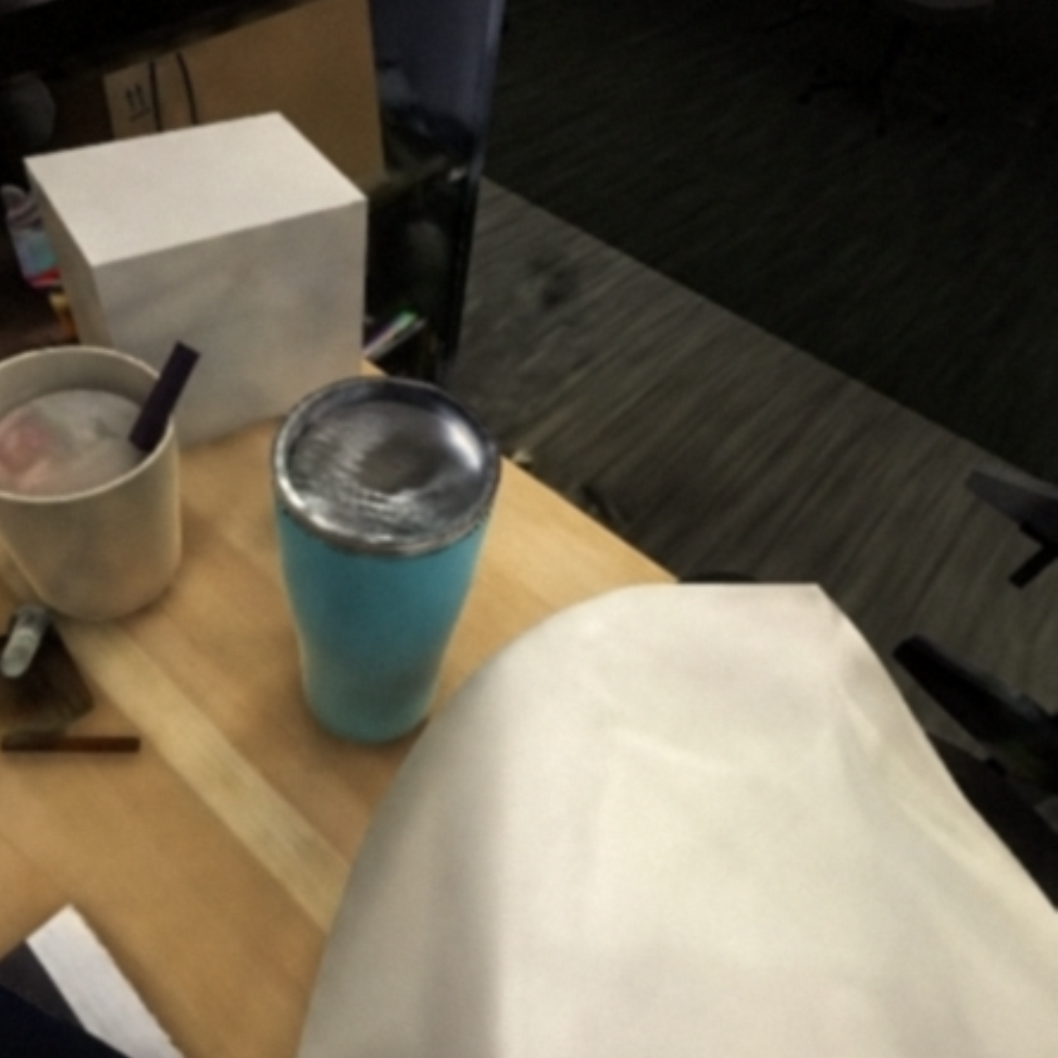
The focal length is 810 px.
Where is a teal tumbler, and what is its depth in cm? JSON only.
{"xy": [365, 649], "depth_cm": 32.8}
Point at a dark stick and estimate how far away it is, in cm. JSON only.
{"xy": [17, 744], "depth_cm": 38.8}
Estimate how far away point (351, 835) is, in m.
0.385
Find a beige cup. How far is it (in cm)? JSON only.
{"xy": [139, 515], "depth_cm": 38.4}
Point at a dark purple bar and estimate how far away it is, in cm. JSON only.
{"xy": [182, 358], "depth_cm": 37.6}
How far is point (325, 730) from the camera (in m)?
0.417
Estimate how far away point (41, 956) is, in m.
0.323
